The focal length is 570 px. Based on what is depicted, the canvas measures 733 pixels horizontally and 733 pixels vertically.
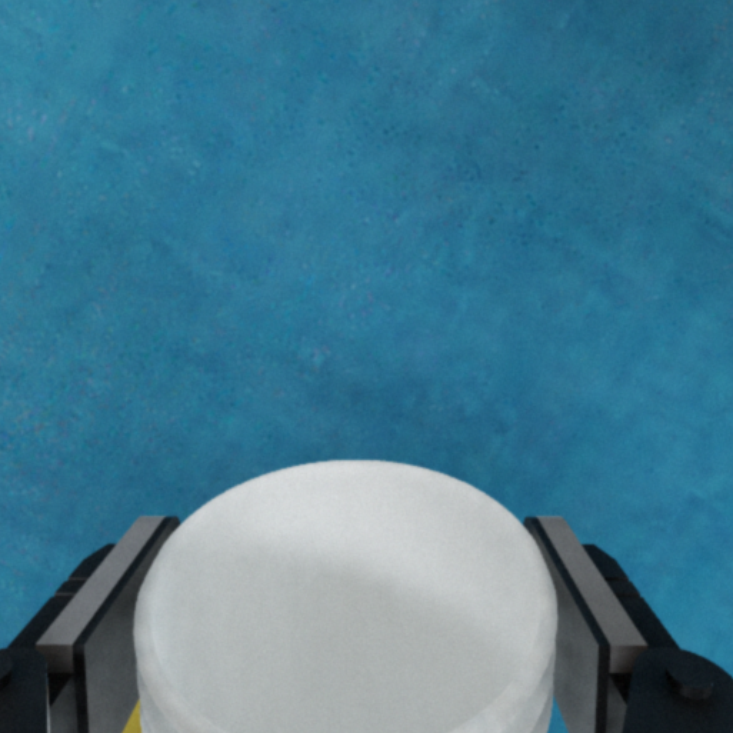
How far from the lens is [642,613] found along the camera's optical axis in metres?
0.09

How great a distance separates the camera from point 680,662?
0.08 metres

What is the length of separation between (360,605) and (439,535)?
2.9cm

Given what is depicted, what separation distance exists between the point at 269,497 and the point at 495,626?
0.177 ft

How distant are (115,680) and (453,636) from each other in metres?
0.07

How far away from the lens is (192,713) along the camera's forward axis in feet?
0.26

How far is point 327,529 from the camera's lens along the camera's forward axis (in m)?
0.14

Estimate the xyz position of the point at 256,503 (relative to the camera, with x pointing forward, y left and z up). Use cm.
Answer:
(13.1, 2.4, -2.9)

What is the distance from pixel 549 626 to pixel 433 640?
57 mm

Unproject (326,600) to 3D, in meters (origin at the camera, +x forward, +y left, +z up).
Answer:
(0.147, 0.009, -0.054)

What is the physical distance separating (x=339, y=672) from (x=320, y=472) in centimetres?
5.2

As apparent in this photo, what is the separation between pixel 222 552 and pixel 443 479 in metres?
0.05

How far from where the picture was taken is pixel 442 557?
136mm

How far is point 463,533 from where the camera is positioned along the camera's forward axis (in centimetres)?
13.0

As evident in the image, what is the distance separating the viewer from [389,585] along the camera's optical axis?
14.5 cm

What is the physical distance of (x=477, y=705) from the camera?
0.13 m

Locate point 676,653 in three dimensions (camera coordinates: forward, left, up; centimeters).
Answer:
(7.9, -4.0, -3.6)

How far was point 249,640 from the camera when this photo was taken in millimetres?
137
